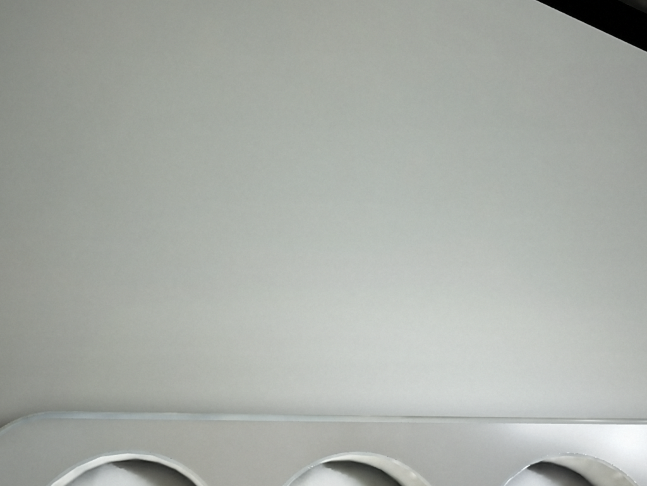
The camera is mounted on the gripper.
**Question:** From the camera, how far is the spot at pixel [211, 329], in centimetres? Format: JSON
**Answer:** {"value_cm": 22.1}

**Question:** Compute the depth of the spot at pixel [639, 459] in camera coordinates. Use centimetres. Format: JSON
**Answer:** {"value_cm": 18.7}

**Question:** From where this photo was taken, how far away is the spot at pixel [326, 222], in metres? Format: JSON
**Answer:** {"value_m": 0.233}

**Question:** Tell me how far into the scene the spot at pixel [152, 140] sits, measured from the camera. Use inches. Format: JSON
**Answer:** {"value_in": 9.1}

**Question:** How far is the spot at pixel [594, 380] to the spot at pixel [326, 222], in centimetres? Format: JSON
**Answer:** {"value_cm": 7.7}

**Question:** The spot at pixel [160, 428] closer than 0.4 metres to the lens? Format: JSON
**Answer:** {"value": true}

